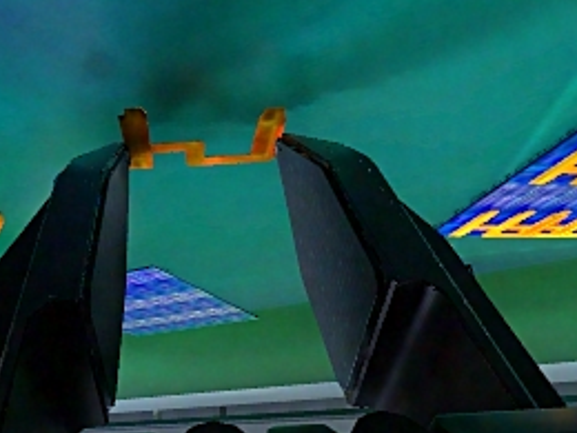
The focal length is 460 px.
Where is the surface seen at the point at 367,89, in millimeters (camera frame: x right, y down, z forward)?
(17, -30, 112)

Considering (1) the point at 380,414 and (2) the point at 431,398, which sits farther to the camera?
(2) the point at 431,398

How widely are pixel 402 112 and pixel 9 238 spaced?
144 mm

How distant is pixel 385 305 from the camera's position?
0.206ft

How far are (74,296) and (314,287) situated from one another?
0.046 meters

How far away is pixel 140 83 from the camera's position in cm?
9.6

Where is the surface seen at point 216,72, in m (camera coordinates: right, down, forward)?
(-0.016, -0.032, 0.097)

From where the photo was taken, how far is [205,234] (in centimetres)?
18.1

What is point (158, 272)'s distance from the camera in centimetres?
21.3

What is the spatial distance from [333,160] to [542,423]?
5.1 centimetres

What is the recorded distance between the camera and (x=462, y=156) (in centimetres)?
15.0

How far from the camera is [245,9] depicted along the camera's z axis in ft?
0.272

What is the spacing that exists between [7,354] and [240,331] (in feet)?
1.112

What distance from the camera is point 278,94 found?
10.8 centimetres

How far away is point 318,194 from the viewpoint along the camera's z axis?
0.262 feet
